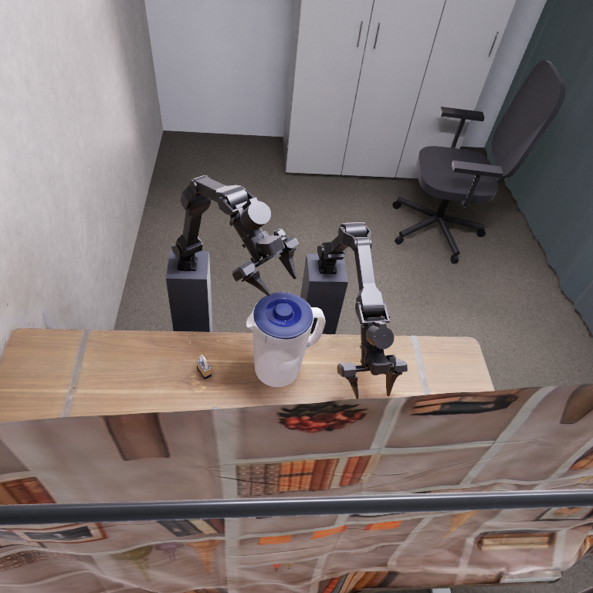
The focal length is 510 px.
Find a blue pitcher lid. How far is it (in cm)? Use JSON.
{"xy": [273, 315], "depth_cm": 134.8}
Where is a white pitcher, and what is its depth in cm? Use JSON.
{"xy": [268, 360], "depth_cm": 140.0}
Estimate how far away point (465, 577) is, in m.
1.192
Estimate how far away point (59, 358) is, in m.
1.512
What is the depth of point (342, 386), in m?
1.540
